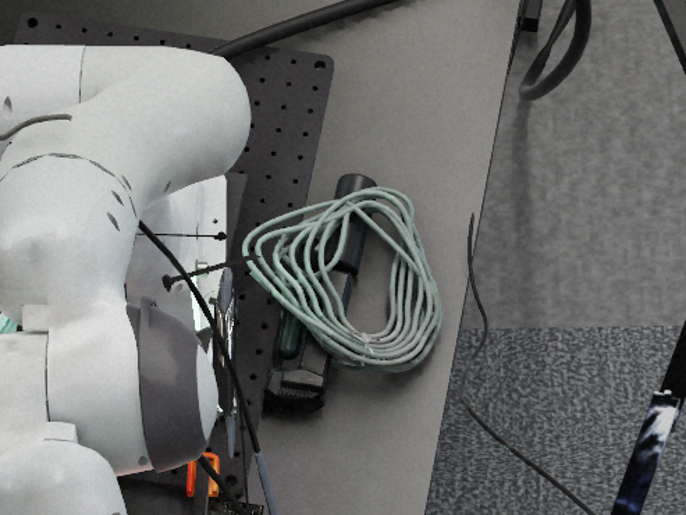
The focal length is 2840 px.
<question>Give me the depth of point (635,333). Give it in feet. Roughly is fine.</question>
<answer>11 feet</answer>
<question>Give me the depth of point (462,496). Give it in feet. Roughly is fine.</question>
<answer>11 feet</answer>
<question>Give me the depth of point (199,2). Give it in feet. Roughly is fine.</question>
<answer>9 feet</answer>
